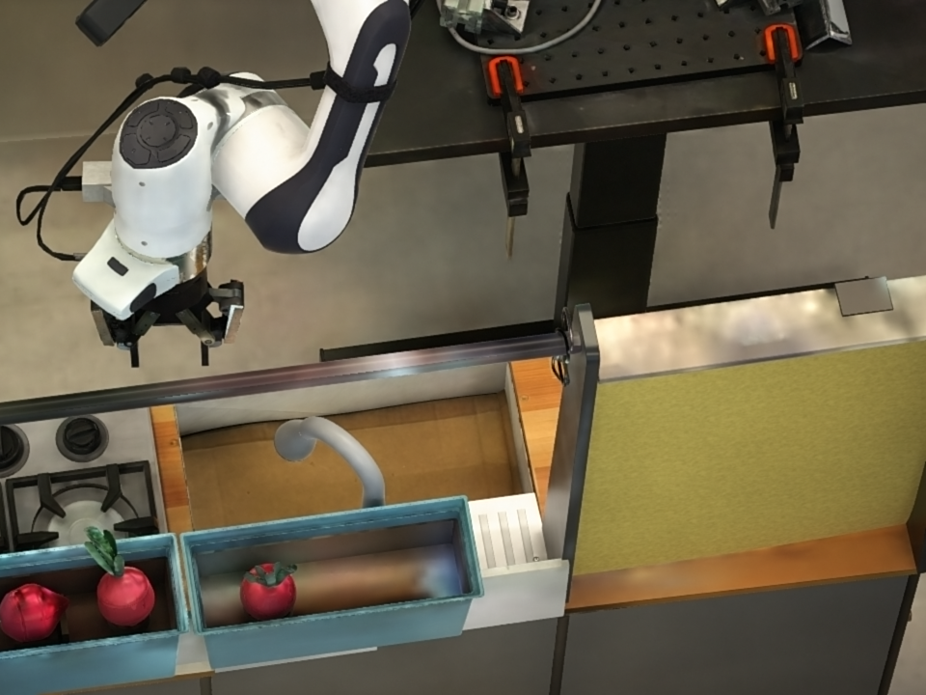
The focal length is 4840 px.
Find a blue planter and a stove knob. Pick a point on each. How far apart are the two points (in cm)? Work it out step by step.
Blue planter: pixel (420, 581), depth ≈ 440.4 cm
Stove knob: pixel (6, 448), depth ≈ 455.0 cm
Difference across the image ≈ 40.3 cm
Depth difference = 455.0 − 440.4 = 14.6 cm
Distance = √(difference across the image² + depth difference²) = √(40.3² + 14.6²) = 42.9 cm
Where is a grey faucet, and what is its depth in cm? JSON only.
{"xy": [300, 433], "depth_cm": 438.8}
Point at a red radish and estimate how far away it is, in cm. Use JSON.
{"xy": [122, 583], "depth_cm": 433.0}
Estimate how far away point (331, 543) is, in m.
4.390
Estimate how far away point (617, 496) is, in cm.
437.3
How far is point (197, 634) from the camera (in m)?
4.312
